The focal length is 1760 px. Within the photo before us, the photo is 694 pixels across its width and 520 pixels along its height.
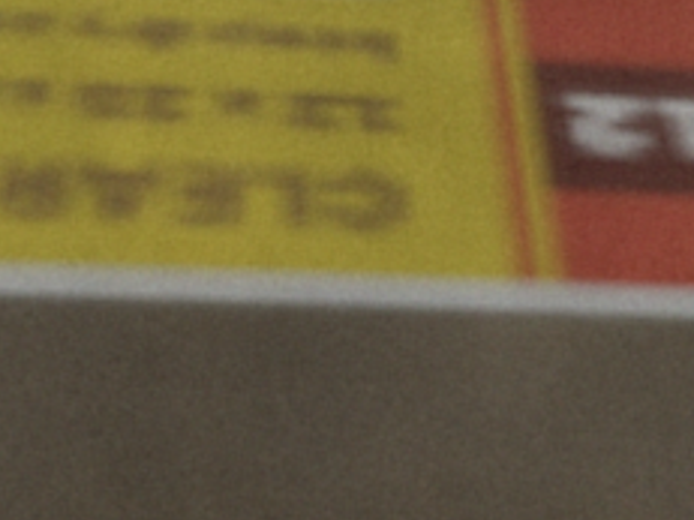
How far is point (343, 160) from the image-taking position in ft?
0.383

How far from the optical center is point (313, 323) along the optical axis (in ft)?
0.346

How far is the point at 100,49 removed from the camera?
0.123 metres

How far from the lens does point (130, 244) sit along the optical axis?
10.9cm

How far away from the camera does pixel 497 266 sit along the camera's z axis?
110mm

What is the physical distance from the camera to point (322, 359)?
4.07 inches

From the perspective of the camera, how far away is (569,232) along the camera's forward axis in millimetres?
113

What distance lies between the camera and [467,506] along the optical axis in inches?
3.78
